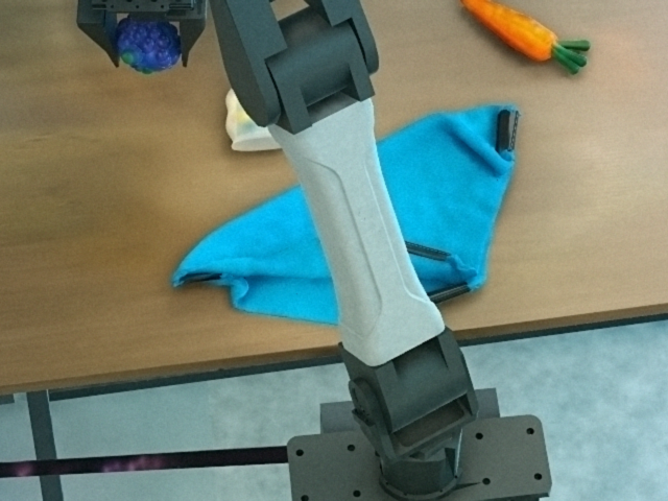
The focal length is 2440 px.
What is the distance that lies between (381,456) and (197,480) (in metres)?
0.94

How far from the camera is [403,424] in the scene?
5.870 ft

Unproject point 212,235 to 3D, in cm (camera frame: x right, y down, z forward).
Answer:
(-9.9, -1.2, 199.2)

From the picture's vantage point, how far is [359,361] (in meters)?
1.78

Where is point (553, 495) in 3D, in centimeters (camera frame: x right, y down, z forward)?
(24.4, 27.2, 271.6)

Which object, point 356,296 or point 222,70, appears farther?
point 222,70

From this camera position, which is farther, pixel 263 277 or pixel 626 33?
pixel 626 33

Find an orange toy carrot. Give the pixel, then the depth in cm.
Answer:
[505, 21], 210.9 cm

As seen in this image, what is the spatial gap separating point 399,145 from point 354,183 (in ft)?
1.14

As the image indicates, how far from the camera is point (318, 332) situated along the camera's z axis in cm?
196.0

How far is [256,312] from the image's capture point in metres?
1.97

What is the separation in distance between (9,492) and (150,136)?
77.6 cm

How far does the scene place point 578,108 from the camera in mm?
2083

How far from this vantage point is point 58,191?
2.04m

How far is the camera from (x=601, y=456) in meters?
2.74

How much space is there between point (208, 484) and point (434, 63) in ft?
2.56

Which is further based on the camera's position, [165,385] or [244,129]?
[165,385]

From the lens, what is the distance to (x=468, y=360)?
2.81 meters
